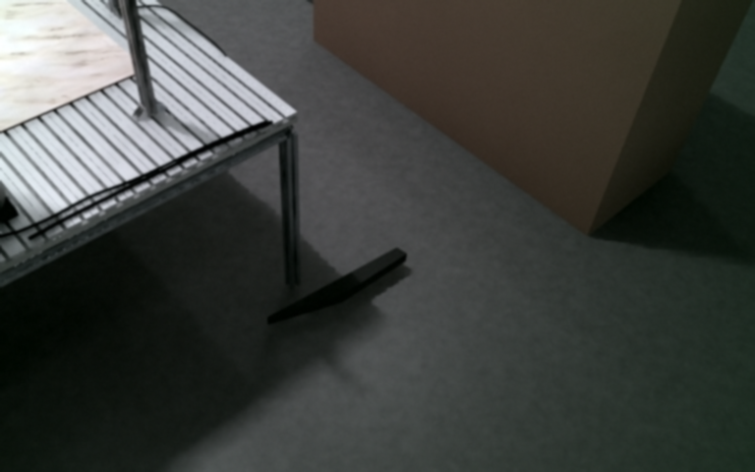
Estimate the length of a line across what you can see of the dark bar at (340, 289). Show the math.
Real span ~ 46.7 cm
Edge pixels: (286, 319), (406, 254)
Apparent span = sqrt((406 - 286)**2 + (319 - 254)**2) = 136 px
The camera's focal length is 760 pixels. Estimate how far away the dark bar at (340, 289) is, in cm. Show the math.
Distance from the camera = focal length * real span / apparent span = 760 * 46.7 / 136 = 261.0 cm
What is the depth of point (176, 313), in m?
2.461
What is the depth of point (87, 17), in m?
2.260
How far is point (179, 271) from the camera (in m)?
2.575
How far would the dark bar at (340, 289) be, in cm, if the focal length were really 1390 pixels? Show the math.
Distance from the camera = focal length * real span / apparent span = 1390 * 46.7 / 136 = 477.3 cm
